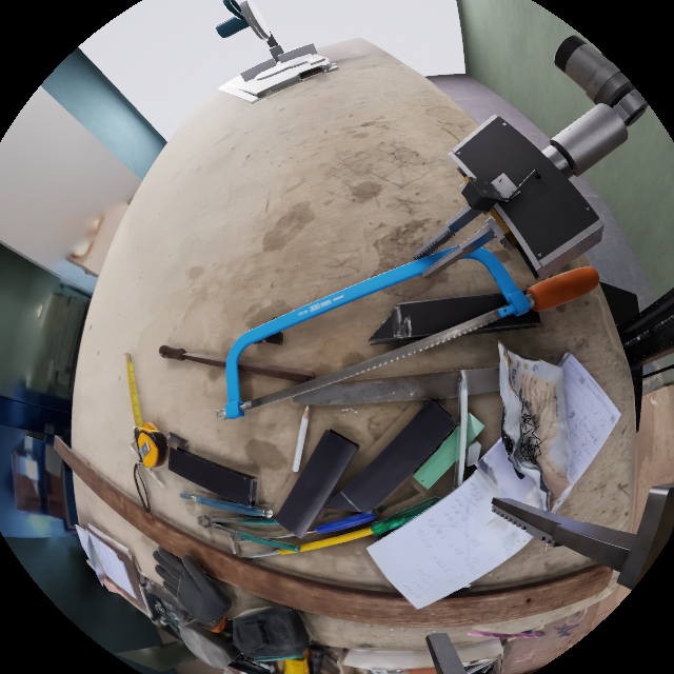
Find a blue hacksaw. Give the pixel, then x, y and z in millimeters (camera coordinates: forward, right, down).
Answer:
[540,293], at (214, 205, -44)

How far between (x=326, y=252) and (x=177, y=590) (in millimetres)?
604

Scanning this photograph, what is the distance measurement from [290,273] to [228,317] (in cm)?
11.6

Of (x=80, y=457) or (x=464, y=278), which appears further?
(x=80, y=457)

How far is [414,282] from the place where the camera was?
12.13 inches

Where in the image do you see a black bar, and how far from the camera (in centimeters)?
(231, 482), 28.1 centimeters

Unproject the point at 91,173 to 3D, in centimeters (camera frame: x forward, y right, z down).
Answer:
(81.8, -134.3, -89.4)

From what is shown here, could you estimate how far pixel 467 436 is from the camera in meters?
0.229

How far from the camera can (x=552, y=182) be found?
149 millimetres

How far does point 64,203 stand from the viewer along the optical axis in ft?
2.285

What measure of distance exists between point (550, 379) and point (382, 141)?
483mm

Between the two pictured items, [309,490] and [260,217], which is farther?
[260,217]

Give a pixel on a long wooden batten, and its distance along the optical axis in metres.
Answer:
[313, 595], 0.209 metres

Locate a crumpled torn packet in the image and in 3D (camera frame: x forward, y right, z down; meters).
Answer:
[537,410], at (0.201, 0.193, 0.070)

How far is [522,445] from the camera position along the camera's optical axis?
0.594 ft

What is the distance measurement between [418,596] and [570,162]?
1.470 ft

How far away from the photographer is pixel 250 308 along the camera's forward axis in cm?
37.4

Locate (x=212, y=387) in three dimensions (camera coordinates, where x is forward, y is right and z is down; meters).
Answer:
(0.353, -0.180, 0.072)

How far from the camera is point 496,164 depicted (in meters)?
0.187

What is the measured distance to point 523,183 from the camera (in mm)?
164

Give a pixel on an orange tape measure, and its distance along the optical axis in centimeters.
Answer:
(149, 447), 31.9 centimeters

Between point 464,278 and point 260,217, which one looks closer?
point 464,278
